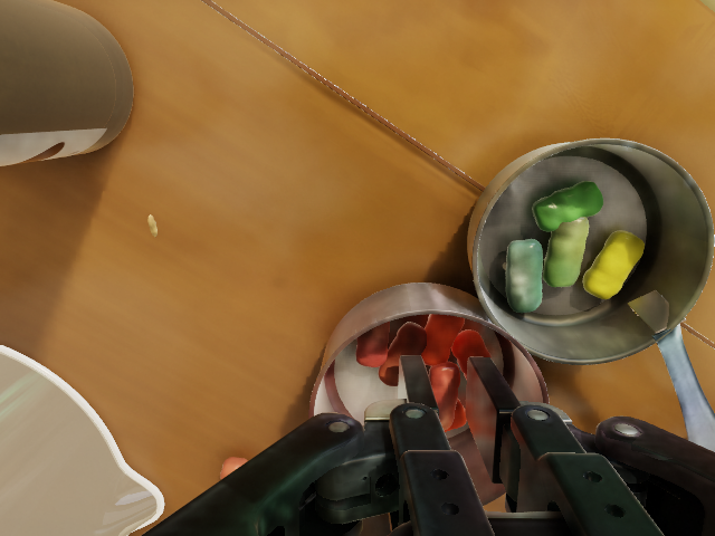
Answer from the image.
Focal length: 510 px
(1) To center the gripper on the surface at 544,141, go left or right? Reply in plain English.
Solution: It's right for the surface at 544,141.
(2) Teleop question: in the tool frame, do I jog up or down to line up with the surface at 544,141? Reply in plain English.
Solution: Move the gripper up.
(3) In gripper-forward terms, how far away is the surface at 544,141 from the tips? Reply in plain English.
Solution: Looks like 1.0 centimeters.
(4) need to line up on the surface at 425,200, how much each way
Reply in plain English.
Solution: Slide 0.6 centimeters left and 5.9 centimeters up.
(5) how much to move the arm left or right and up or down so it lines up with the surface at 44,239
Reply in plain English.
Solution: Jog 13.4 centimeters left and 4.6 centimeters up.
